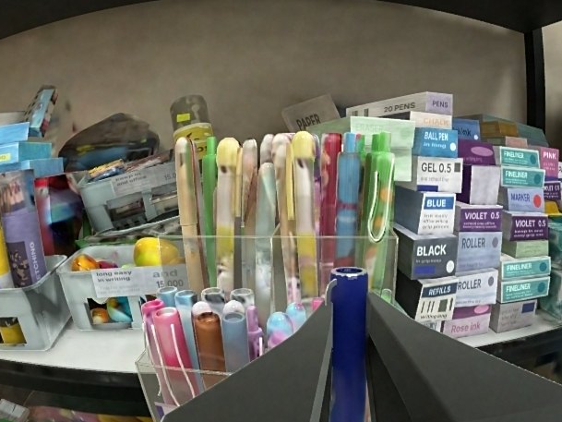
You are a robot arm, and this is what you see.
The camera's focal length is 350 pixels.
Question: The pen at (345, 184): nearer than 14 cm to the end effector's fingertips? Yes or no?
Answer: Yes.

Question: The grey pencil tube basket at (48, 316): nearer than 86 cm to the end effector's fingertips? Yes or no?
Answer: Yes.

